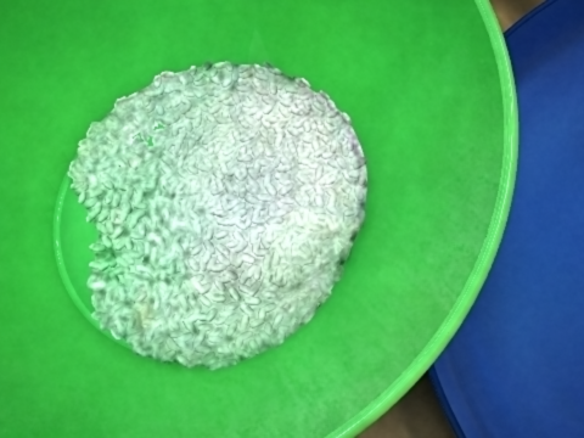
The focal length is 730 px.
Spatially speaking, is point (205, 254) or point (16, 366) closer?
point (16, 366)

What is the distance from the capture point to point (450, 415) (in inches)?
6.85

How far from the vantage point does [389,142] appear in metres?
0.19

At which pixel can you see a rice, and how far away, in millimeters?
(263,180), 209 millimeters

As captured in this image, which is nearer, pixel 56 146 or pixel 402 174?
pixel 402 174

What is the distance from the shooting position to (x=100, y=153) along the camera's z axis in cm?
22.2

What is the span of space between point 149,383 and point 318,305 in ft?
0.16

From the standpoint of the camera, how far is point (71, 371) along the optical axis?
185 millimetres

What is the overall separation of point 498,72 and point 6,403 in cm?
12.9

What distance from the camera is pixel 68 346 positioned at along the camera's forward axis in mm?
194

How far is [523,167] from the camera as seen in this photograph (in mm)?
213

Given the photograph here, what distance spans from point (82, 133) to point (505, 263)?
0.13 meters

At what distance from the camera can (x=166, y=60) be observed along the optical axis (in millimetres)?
223

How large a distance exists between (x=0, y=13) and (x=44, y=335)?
0.09 metres

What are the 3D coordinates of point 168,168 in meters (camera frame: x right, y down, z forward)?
(-0.037, -0.015, 0.217)

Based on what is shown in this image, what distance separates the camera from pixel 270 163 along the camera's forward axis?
0.21 meters

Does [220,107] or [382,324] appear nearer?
[382,324]

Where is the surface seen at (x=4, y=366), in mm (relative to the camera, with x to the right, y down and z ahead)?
(-70, 36, 175)
